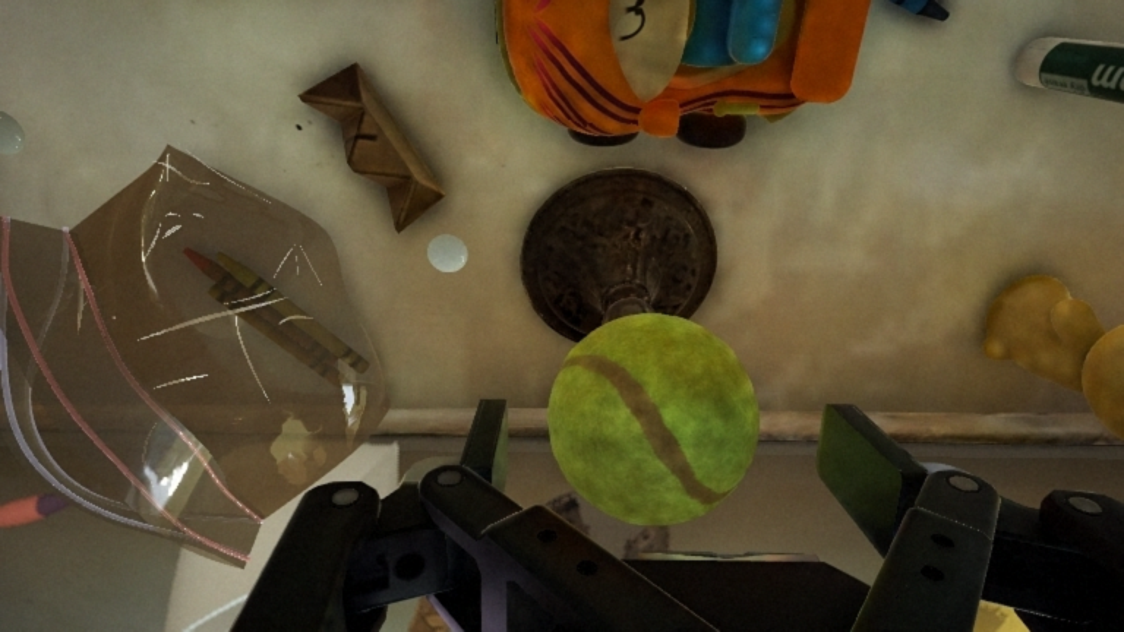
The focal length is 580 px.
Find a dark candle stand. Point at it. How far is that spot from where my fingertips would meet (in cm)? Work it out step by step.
Where the fingertips would meet: pixel (656, 410), depth ≈ 17.1 cm
Dark candle stand: pixel (624, 247), depth ≈ 25.5 cm
Ahead = object depth - fingertip depth = 25.5 - 17.1 = 8.4 cm
Right of the fingertips ≈ -0.1 cm
Down from the fingertips ≈ -5.8 cm
Total distance = √(ahead² + right² + down²) = √(8.4² + (-0.1)² + (-5.8)²) = 10.2 cm
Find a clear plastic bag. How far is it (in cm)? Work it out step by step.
Location: (189, 325)
Opposite edges: (89, 514), (259, 190)
Apparent size = √((259 - 89)² + (514 - 190)²) = 366 px
Real size ≈ 13.8 cm
Depth = focal length × real size / apparent size = 580 × 13.8 / 366 = 21.9 cm
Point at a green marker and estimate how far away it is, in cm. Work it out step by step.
Location: (1051, 68)
Opposite edges: (1066, 92), (1077, 39)
Apparent size = √((1077 - 1066)² + (92 - 39)²) = 54 px
Real size ≈ 1.9 cm
Depth = focal length × real size / apparent size = 580 × 1.9 / 54 = 20.4 cm
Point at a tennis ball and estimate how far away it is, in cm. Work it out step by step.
Location: (624, 444)
Opposite edges: (547, 419), (759, 419)
Apparent size = 759 - 547 = 212 px
Real size ≈ 6.0 cm
Depth = focal length × real size / apparent size = 580 × 6.0 / 212 = 16.4 cm
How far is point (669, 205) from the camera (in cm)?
26.0
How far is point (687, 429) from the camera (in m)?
0.15
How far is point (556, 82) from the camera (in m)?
0.19
